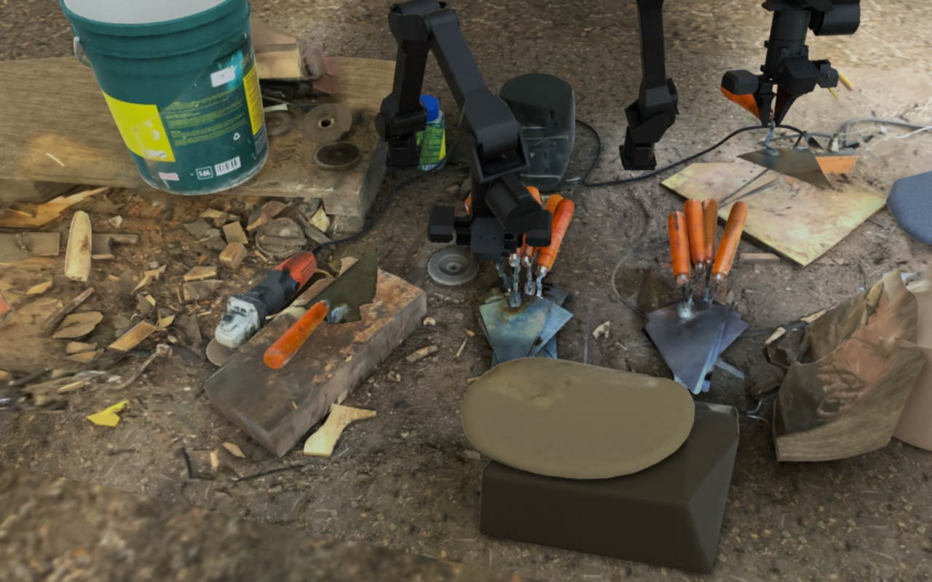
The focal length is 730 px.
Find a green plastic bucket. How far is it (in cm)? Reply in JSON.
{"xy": [167, 102], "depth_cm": 124.4}
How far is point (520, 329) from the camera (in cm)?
121.4
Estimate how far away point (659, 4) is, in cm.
117.1
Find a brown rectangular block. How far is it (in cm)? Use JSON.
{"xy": [280, 395], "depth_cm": 109.7}
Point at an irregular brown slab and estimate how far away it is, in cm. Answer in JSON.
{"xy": [821, 393], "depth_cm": 108.1}
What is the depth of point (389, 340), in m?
1.221
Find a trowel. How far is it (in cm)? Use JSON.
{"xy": [514, 328], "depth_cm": 121.7}
